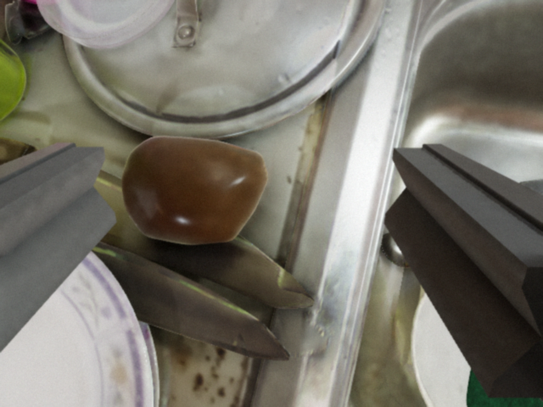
Query: Which one is more in the foreground, the kitchen knife at pixel <225, 320> or the spot at pixel <422, 156>?
Result: The spot at pixel <422, 156>.
Query: I need the actual distance from the kitchen knife at pixel <225, 320> to the spot at pixel <422, 156>, not the on-screen one. Give it in centimetres.
Result: 15 centimetres.
Query: From where this photo was taken, how far away is the spot at pixel <173, 253>, in centimetres?
Result: 23 centimetres.
Query: distance camera the spot at pixel <424, 72>
Give it in centimetres.
Result: 34 centimetres.
Query: dist the spot at pixel <471, 34> to the spot at pixel <424, 72>, in centimetres?
Result: 4 centimetres.
Query: Say whether the spot at pixel <43, 308> is located less than 9.2 centimetres from the camera that shot this. Return a boolean.
Result: False
